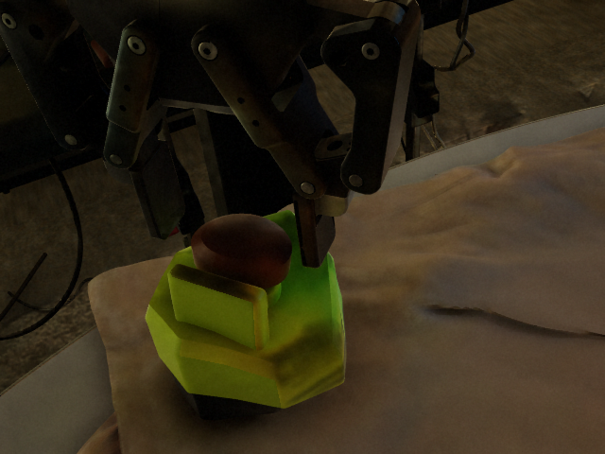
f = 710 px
### How much distance lies between point (96, 28) and the yellow-green faceted block near (248, 340), point to point? Round it.
~12 cm

### Going by depth from the camera, is point (525, 266) the nearer one relative to the yellow-green faceted block near (248, 340)?
no

### Compare the depth of point (392, 215) and point (107, 134); which is closer to the camera?
point (107, 134)

### how far away is point (561, 52) from the camera in this shot
Round it.
~194 cm

### Which is the far one, point (96, 28) or point (584, 49)?
point (584, 49)

### Guess how far point (167, 189) is from the lens. Round it.
~29 cm

### If I drew a straight line from point (584, 49) to point (107, 134), how long would it be? Round it.
~193 cm

